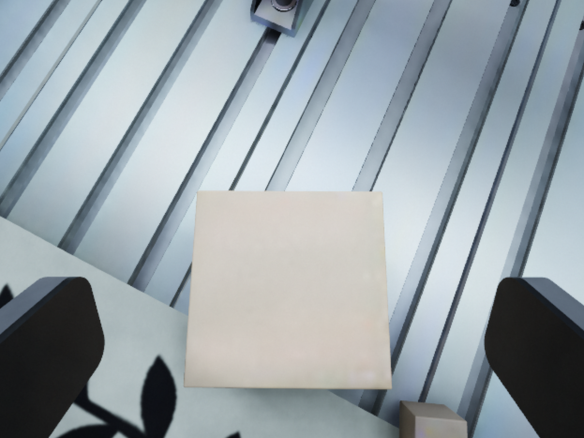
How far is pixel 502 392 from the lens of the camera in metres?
0.148

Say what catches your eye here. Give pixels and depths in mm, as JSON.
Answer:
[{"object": "large wooden cube", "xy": [268, 257], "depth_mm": 103}]

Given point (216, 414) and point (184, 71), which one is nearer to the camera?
point (216, 414)

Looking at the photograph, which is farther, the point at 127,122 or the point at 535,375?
the point at 127,122

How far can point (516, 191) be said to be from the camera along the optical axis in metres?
0.167

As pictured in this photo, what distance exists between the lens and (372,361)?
0.315ft

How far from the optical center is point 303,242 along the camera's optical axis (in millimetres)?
104

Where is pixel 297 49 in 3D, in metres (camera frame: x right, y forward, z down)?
(0.003, 0.186, -0.093)

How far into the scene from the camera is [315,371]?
0.096m

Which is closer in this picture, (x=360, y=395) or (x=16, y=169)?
(x=360, y=395)

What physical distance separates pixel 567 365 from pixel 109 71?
219 millimetres

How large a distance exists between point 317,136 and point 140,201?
9.5 centimetres

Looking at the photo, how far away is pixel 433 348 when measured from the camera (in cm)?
15.2

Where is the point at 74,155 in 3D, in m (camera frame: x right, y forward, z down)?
(-0.111, 0.174, -0.033)

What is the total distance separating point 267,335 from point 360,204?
0.048 meters

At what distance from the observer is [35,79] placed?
0.184 m

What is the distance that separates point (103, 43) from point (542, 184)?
0.817 ft

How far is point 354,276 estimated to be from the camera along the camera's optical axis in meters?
0.101
